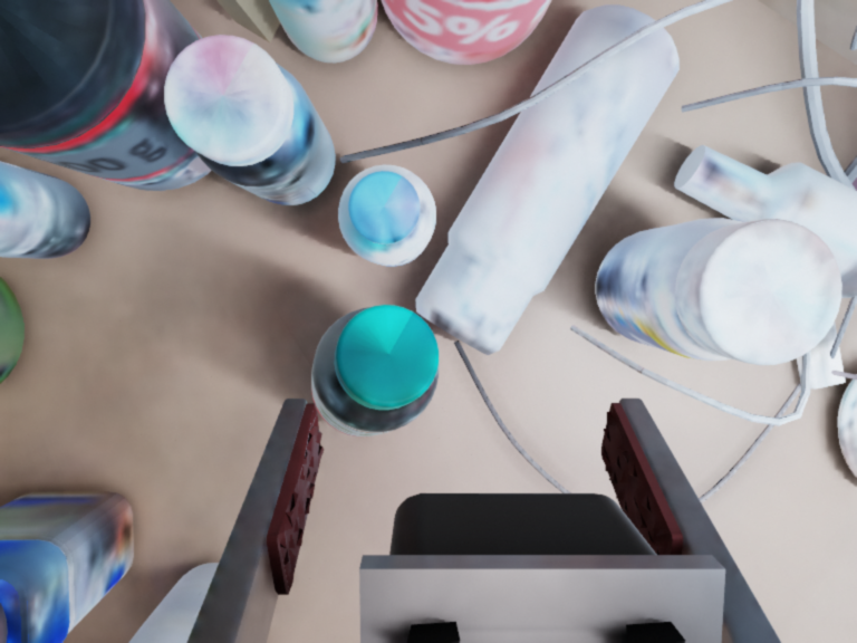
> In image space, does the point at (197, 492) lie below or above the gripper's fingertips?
below
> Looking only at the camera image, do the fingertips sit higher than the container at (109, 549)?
yep
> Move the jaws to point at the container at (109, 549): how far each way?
left 16.7 centimeters and down 14.6 centimeters
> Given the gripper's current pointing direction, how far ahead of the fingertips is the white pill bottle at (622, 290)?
approx. 12.2 centimeters
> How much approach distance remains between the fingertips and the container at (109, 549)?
approx. 7.8 centimeters
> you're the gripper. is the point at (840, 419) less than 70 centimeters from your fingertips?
yep
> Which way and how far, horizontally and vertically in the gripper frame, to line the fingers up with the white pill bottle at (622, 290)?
right 8.0 centimeters and down 2.4 centimeters
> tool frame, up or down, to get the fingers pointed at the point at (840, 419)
down
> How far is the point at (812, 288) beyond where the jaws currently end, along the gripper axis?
approx. 6.8 centimeters
